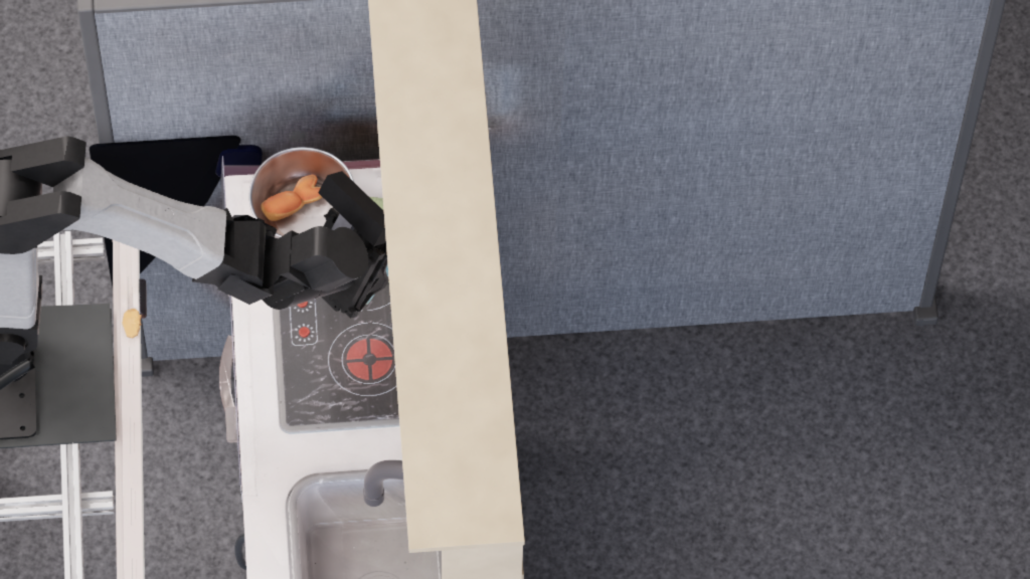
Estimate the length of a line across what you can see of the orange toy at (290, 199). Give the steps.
Real size ~ 6.8 cm
Edge pixels: (264, 214), (314, 186)
Size in pixels = sqrt((314 - 264)**2 + (214 - 186)**2) = 57 px
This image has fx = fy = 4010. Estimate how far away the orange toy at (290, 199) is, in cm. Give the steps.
Depth = focal length * real size / size in pixels = 4010 * 6.8 / 57 = 478.4 cm
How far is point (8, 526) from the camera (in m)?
5.067
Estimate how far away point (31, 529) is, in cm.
506.5
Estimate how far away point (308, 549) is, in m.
4.433
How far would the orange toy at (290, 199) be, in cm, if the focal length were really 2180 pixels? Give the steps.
Depth = focal length * real size / size in pixels = 2180 * 6.8 / 57 = 260.1 cm
